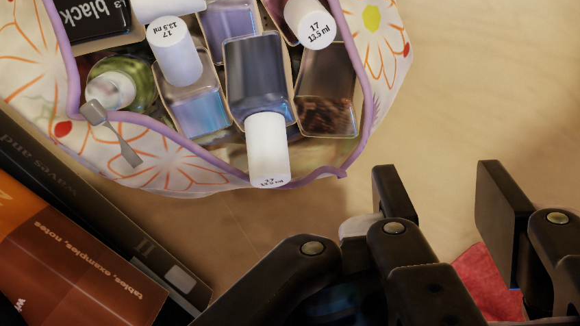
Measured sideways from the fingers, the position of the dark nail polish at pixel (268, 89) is 55 millimetres left.
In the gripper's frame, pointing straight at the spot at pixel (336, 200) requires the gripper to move down.
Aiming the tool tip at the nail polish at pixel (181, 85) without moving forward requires 95 millimetres left and 12 millimetres up.
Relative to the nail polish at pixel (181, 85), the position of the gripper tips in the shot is lower.
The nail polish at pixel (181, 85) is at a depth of 250 millimetres.
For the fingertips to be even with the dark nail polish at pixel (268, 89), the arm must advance 73 millimetres.
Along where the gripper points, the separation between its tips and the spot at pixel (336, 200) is 150 millimetres.
